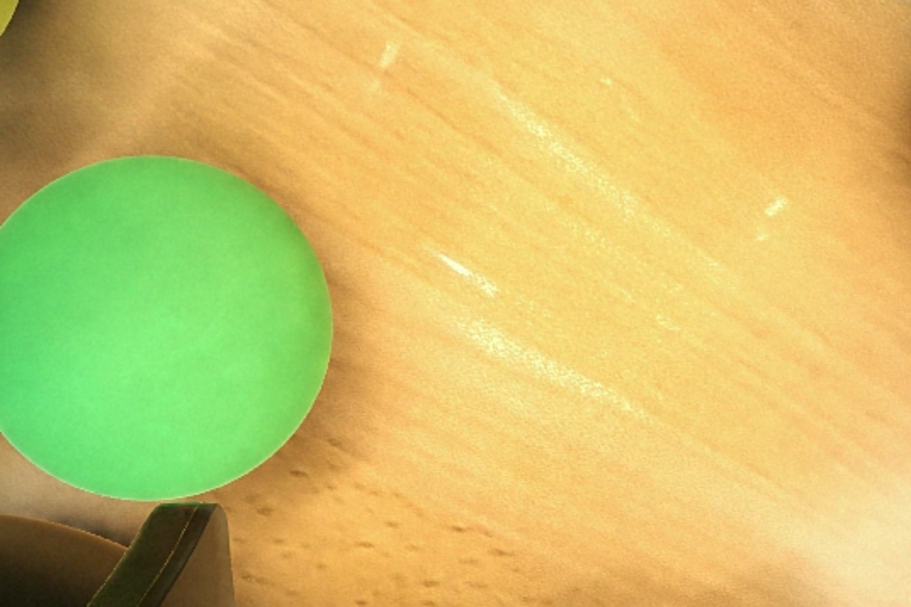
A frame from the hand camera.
**displacement to the green ball near (113, 259), fingertip origin, gripper axes
1: right 68 mm, then down 24 mm, then forward 39 mm 2: right 68 mm, then up 24 mm, then forward 39 mm 3: left 68 mm, then down 24 mm, then forward 39 mm 4: left 68 mm, then up 24 mm, then forward 39 mm**
4

**With 23 mm more along my pointing direction, would I still be short of pixel (187, 254)?
1: Yes 2: No**
1

**aligned with pixel (187, 254) within 40 mm?
1: Yes 2: No**
2

**please estimate depth for pixel (63, 135)
1: 205 mm 2: 120 mm 3: 70 mm 4: 41 mm**
1

**What would it take, sideways and vertically, for the arm to point at pixel (63, 135)?
1: right 96 mm, then down 33 mm 2: left 96 mm, then down 33 mm 3: right 96 mm, then up 33 mm 4: left 96 mm, then up 33 mm**
4

